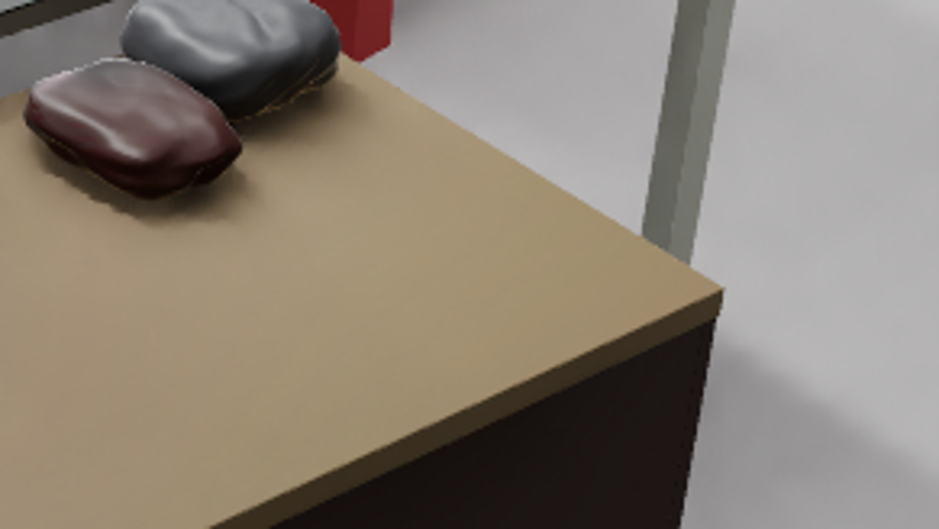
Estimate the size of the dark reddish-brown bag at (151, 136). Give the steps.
Real size ≈ 16.1 cm
Edge pixels: (45, 78), (222, 174)
Size in pixels = √((222 - 45)² + (174 - 78)²) = 201 px
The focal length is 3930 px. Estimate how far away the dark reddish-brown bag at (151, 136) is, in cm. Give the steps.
Depth = focal length × real size / size in pixels = 3930 × 16.1 / 201 = 314.8 cm
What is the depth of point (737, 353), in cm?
418.0
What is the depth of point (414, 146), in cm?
307.9
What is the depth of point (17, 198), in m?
2.973
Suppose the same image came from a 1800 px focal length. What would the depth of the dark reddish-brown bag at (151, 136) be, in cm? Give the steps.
Depth = focal length × real size / size in pixels = 1800 × 16.1 / 201 = 144.2 cm
